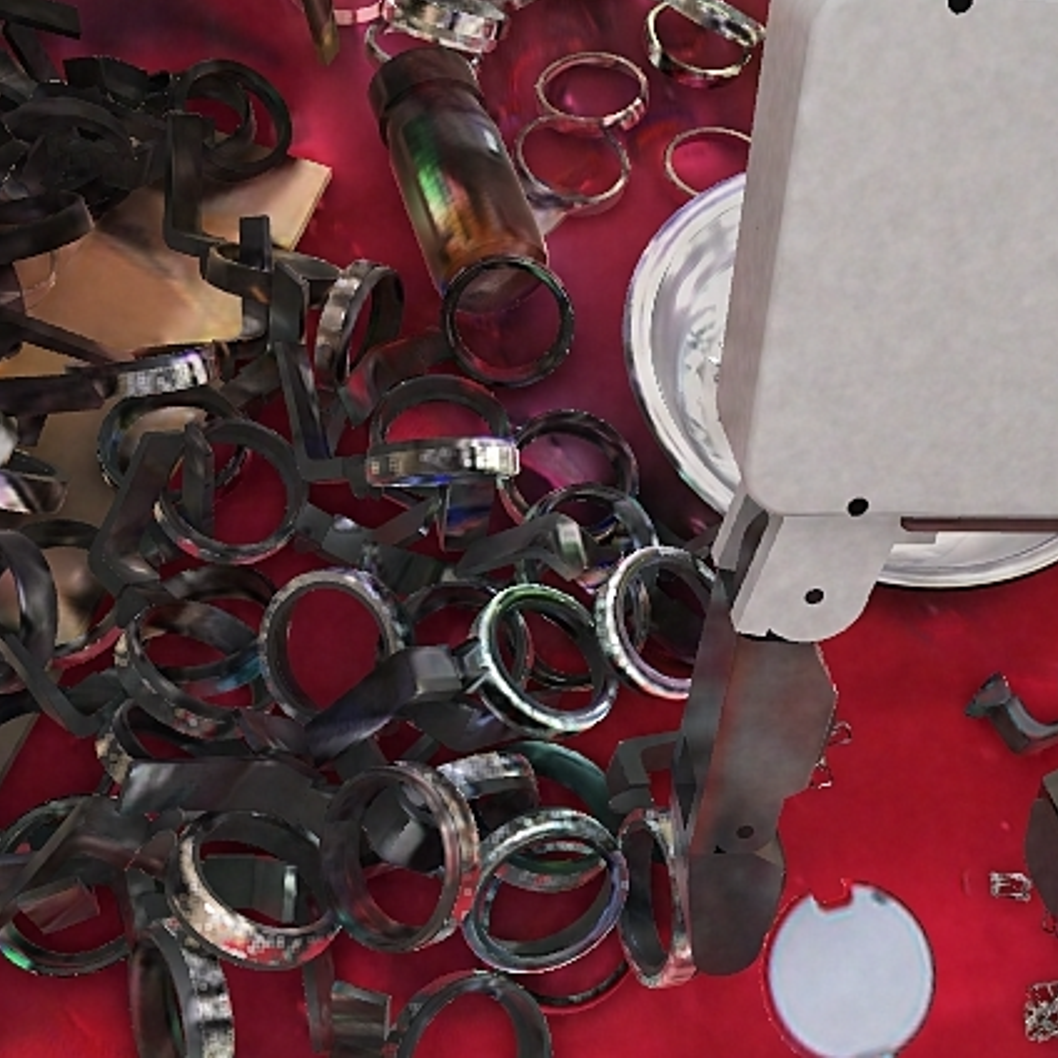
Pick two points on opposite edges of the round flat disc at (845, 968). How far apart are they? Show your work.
True size: about 6.0 cm
Endpoints: (761, 968), (935, 968)
Size in the image = 935 - 761 = 174 px
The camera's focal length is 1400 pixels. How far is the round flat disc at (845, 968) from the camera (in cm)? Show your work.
Depth = focal length * true size / size in the image = 1400 * 6.0 / 174 = 48.3 cm
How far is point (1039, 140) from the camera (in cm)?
29.5
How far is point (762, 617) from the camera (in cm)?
35.0
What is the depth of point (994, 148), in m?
0.294
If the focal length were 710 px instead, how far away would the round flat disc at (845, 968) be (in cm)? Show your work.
Depth = focal length * true size / size in the image = 710 * 6.0 / 174 = 24.5 cm
